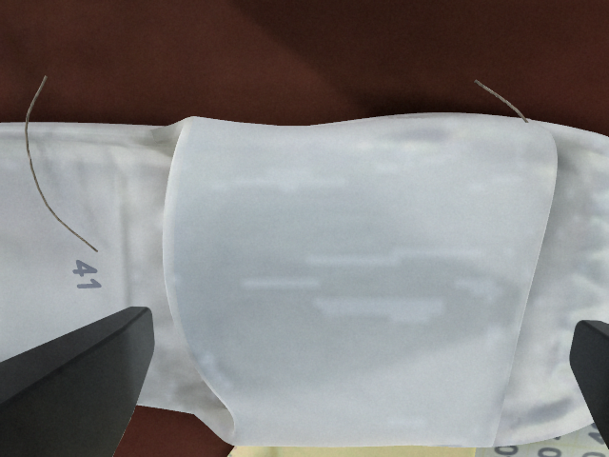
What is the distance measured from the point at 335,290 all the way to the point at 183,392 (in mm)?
85

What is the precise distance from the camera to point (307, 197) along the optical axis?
0.313 feet

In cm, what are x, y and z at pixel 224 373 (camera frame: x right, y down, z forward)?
(-1.7, 3.0, 10.9)

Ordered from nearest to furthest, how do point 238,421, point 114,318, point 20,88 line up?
point 114,318, point 238,421, point 20,88

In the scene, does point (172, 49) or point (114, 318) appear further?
point (172, 49)

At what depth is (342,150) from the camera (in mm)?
102

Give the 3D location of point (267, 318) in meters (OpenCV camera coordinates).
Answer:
(-0.007, 0.017, 0.100)

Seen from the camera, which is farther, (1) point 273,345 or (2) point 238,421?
(2) point 238,421

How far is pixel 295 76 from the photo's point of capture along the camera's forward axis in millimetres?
138

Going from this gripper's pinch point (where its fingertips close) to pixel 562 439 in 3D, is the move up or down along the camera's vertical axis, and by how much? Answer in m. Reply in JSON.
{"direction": "down", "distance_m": 0.046}

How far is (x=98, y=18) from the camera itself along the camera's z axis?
138 millimetres

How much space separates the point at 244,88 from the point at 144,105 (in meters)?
0.029

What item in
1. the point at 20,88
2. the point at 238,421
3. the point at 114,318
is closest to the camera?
the point at 114,318

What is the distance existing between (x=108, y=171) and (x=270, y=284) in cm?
7.0

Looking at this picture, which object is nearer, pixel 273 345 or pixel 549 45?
pixel 273 345

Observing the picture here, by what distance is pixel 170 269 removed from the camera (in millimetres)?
90

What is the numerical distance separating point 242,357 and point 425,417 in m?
0.051

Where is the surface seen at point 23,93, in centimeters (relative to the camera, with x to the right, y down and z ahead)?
(-8.0, -3.8, 14.6)

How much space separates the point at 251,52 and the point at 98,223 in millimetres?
64

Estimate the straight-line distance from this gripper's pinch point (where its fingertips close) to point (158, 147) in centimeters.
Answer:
7.0

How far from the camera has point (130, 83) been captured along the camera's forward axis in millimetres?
143

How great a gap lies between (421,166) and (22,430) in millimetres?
80

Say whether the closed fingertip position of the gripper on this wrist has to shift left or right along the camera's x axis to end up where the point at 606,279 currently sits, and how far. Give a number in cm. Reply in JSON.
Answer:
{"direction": "right", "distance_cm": 6.9}

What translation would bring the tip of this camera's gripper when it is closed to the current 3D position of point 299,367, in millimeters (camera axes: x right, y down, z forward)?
(-13, 7, 2)

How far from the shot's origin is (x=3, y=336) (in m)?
0.165

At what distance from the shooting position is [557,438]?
0.551ft

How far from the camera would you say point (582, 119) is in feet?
0.445
